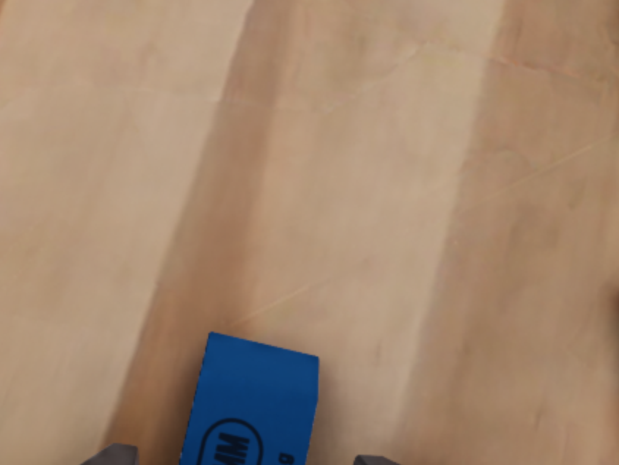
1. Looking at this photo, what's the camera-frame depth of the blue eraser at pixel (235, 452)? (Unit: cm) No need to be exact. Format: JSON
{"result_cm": 11}
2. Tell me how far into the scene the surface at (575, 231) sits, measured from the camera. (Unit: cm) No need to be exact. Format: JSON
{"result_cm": 14}
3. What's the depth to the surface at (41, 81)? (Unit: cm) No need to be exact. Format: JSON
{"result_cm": 13}
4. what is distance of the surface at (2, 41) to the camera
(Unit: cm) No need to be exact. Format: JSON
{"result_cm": 13}
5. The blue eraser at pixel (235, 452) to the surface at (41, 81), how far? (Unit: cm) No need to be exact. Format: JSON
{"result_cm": 8}
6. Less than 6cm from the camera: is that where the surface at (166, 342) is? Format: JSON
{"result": false}
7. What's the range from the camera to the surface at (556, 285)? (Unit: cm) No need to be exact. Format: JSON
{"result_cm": 14}
